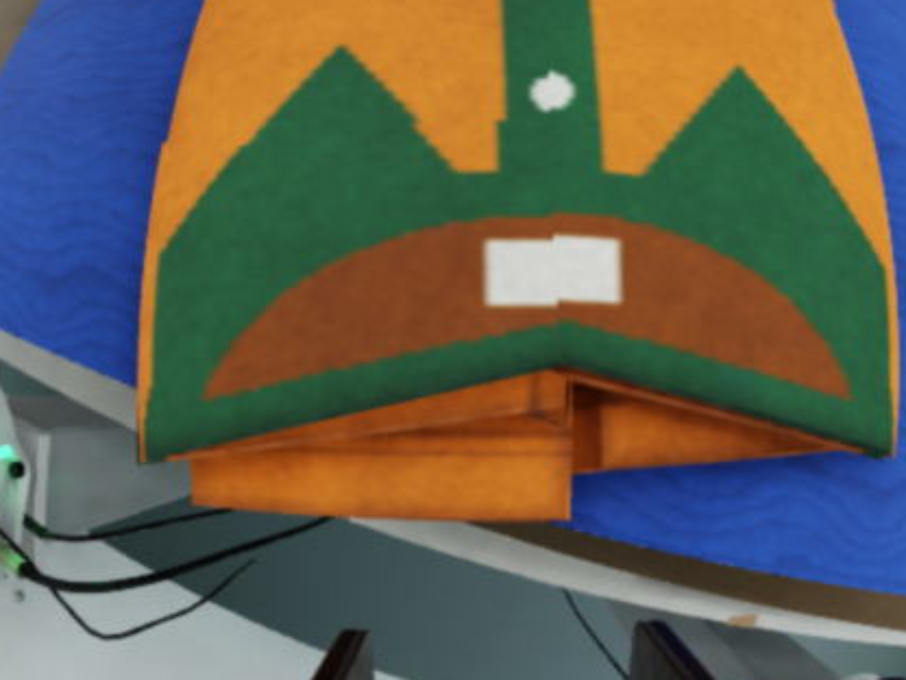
Q1. Report fingertip-to-pixel (68, 29) range.
A1. 260 mm

Q2. How much higher or lower than the tool line is pixel (828, 521), as seen by the wrist camera?
A2. up: 24 mm

Q3. how far ahead of the gripper tips is pixel (828, 521) along its axis
A3. 10 mm

Q4. For alignment with pixel (828, 521), what lateral step should the arm take?
A4. right: 90 mm

